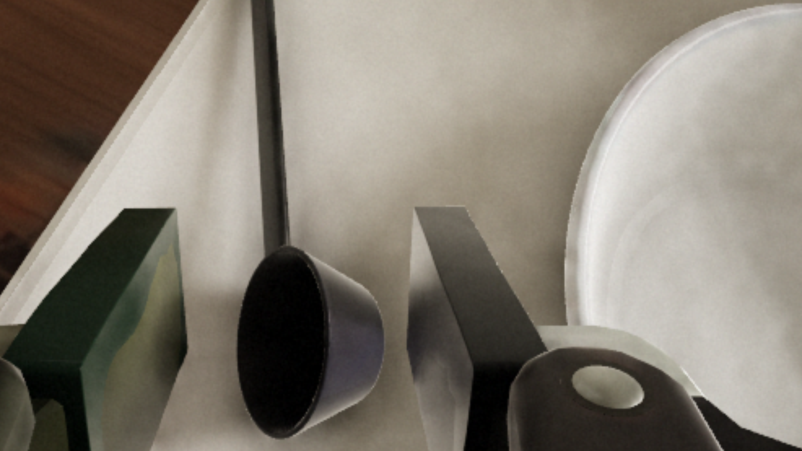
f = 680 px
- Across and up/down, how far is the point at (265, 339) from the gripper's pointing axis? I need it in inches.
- 0.3 in to the left, 1.4 in down
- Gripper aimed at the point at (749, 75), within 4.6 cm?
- Nope
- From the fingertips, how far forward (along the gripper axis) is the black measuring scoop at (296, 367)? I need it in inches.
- 1.5 in
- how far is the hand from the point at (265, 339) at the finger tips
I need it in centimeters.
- 5.5 cm
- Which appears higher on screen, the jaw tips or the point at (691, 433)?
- The jaw tips
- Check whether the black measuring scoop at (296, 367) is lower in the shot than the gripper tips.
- Yep
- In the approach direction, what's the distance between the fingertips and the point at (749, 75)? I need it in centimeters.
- 7.2 cm
